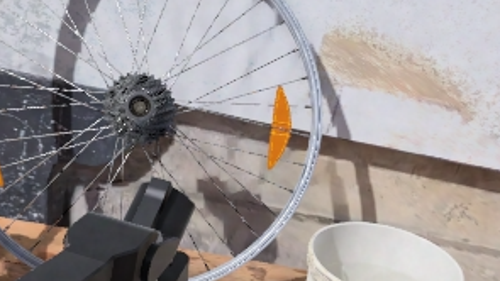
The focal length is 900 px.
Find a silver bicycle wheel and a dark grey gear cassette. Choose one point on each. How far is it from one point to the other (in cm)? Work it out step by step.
Silver bicycle wheel: pixel (288, 16), depth ~ 141.1 cm
Dark grey gear cassette: pixel (144, 88), depth ~ 132.2 cm
Gap across the image ~ 24.4 cm
Depth gap = 141.1 - 132.2 = 8.9 cm
Total distance = sqrt(gap across the image**2 + depth gap**2) = sqrt(24.4**2 + 8.9**2) = 26.0 cm
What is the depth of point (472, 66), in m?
1.51
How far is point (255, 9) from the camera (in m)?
1.45
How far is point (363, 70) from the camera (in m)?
1.50
